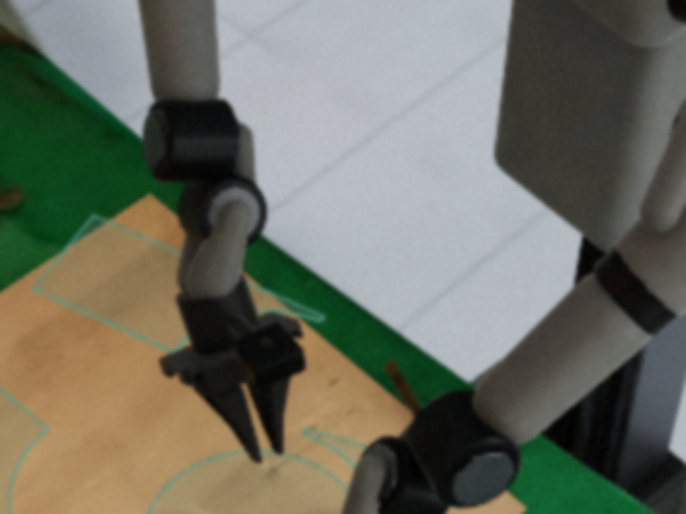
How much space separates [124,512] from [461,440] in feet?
1.246

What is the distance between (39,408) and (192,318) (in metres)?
0.198

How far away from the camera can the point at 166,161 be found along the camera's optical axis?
5.357 ft

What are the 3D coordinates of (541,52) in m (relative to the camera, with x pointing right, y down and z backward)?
(0.172, -0.178, -1.876)

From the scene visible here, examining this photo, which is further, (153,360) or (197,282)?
(153,360)

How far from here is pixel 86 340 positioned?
183.5 centimetres

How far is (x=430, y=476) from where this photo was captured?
1466 mm

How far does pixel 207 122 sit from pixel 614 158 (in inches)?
16.26

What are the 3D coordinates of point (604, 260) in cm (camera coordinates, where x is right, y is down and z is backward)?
(17.5, 0.2, -144.4)

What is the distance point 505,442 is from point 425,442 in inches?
2.18

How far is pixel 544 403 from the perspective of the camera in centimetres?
144.7

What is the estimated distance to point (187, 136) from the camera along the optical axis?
1.628 metres

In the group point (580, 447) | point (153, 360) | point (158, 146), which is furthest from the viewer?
point (580, 447)

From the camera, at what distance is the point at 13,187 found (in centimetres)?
195.2

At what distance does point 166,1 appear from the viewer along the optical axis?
165.4 cm

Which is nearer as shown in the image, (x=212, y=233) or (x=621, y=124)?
(x=212, y=233)

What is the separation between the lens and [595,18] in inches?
70.65

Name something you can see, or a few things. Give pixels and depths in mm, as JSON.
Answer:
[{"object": "brown plywood board", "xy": [98, 495], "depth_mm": 1731}]
